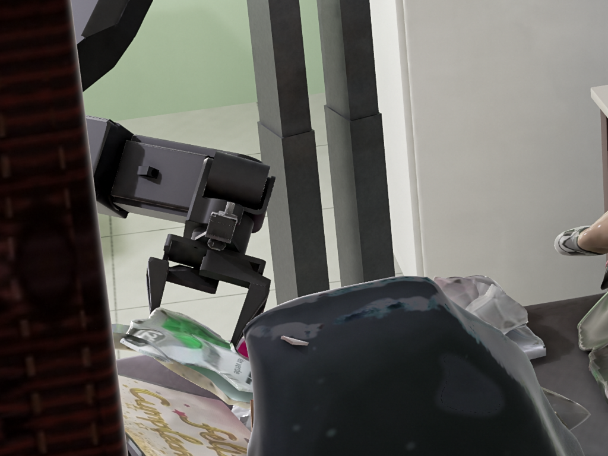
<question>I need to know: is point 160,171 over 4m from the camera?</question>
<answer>no</answer>
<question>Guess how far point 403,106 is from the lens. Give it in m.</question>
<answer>It's roughly 3.96m from the lens.</answer>
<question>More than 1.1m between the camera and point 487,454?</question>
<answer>yes</answer>
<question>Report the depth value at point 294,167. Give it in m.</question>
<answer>Looks like 2.64m.</answer>
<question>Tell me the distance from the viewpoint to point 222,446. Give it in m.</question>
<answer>2.00m or so.</answer>
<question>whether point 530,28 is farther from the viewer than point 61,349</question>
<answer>yes</answer>
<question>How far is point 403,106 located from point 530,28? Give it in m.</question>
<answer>Approximately 0.28m.</answer>
